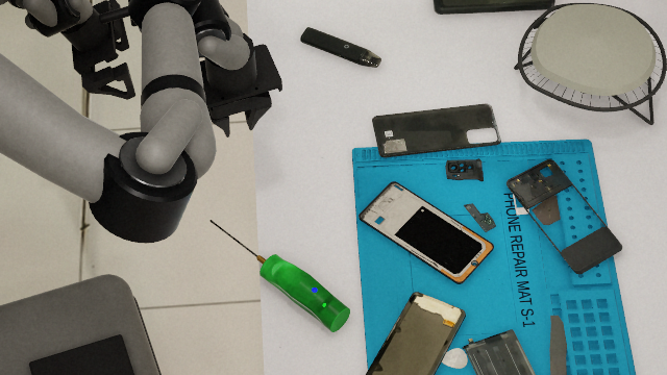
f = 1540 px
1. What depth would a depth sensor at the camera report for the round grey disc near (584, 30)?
1.89 m
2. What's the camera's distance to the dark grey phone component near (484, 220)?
1.86 m
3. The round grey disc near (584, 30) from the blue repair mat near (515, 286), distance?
0.33 m
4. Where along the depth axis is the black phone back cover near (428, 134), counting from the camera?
1.94 m
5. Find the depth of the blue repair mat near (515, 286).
1.81 m
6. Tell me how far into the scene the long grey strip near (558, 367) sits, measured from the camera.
1.74 m
